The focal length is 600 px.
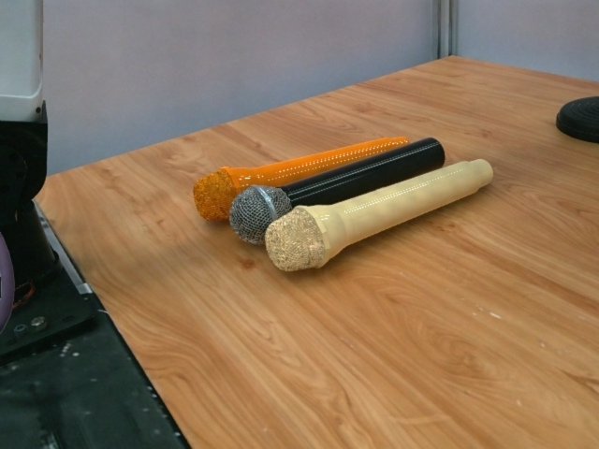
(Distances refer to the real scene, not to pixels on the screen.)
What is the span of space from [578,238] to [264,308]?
10.07 inches

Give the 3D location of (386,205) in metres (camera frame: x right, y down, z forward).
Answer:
(0.071, -0.016, 0.487)

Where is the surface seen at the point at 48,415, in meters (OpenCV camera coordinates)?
(-0.151, 0.115, 0.358)

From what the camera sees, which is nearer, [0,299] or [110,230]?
[0,299]

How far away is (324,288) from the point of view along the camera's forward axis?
0.45 metres

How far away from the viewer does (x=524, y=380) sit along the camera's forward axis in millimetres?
348

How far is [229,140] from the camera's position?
2.490ft

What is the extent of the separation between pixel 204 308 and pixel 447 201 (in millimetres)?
235

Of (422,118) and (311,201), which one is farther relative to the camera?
(422,118)

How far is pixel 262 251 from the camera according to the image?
0.51 meters

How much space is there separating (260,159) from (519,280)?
0.35 m

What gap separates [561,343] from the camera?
37.1 cm

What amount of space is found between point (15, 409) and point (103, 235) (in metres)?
0.23

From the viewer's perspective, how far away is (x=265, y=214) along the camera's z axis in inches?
19.12

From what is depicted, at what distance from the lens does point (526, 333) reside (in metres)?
0.38

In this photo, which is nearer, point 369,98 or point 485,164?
point 485,164

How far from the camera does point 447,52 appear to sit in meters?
1.05
